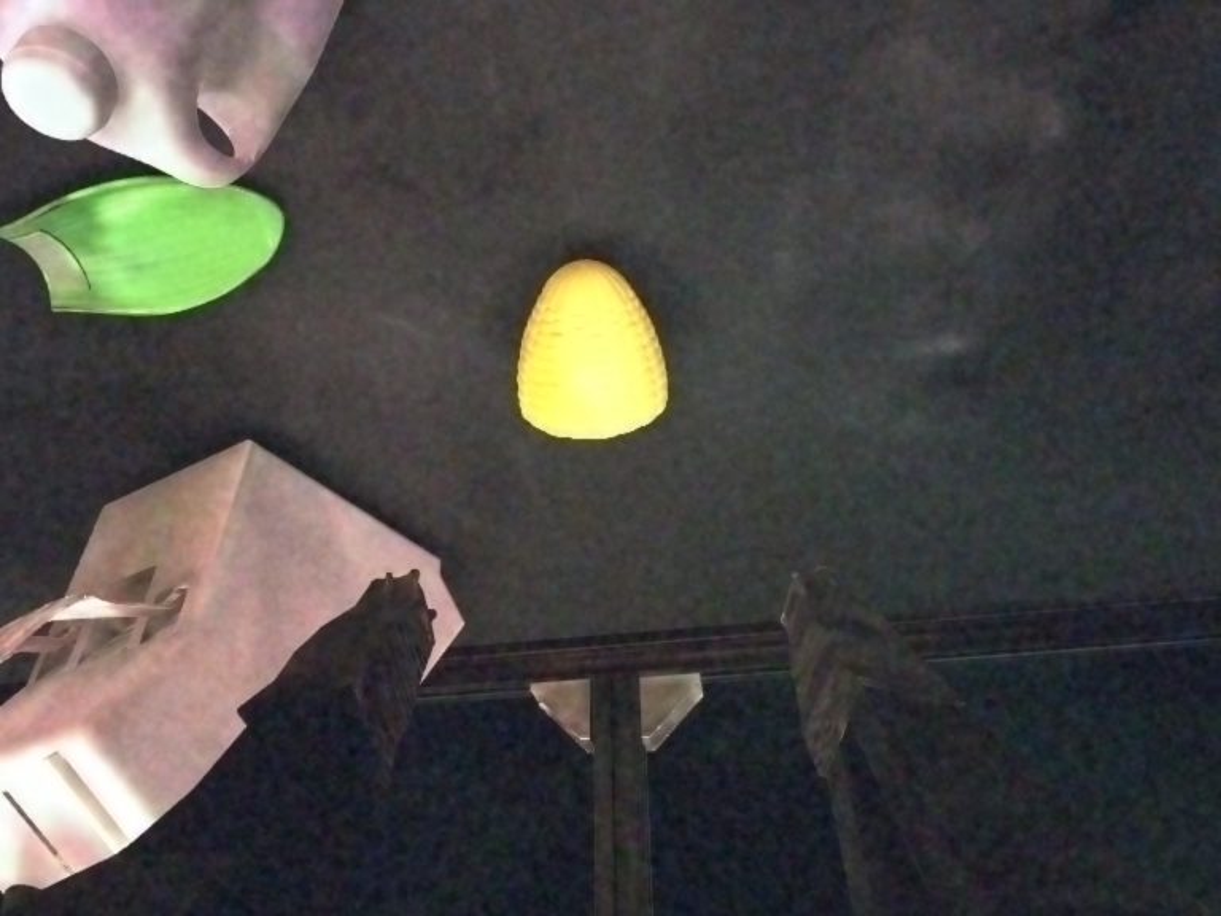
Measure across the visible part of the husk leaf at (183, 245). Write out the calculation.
Physical span: about 6.1 cm
Opposite edges: (19, 245), (278, 245)
Apparent span = 278 - 19 = 259 px
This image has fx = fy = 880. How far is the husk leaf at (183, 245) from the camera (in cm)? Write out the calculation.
Distance = focal length * physical span / apparent span = 880 * 6.1 / 259 = 20.7 cm
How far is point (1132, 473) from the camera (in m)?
0.299
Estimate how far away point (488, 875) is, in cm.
36.5
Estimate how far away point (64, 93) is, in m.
0.109
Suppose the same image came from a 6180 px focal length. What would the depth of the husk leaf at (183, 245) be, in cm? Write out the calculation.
Distance = focal length * physical span / apparent span = 6180 * 6.1 / 259 = 145.6 cm
